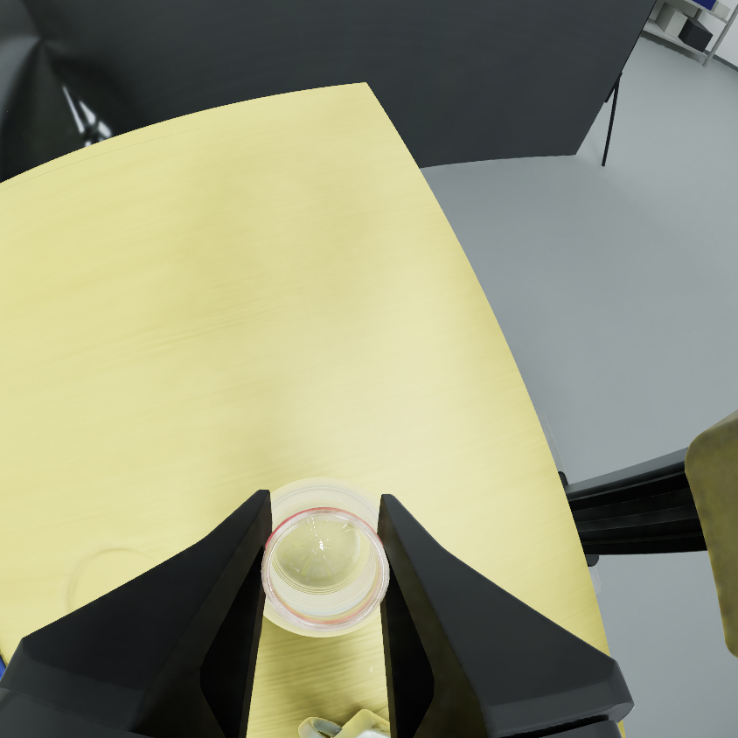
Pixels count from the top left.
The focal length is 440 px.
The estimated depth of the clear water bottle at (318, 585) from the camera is 26.6 centimeters.
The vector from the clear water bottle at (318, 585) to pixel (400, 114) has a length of 126.8 centimeters.
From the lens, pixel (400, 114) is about 115.9 centimeters away.
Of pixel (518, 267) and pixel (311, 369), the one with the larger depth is pixel (518, 267).
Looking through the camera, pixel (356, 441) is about 32.9 centimeters away.
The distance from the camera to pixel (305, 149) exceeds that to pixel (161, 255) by 6.4 centimeters.
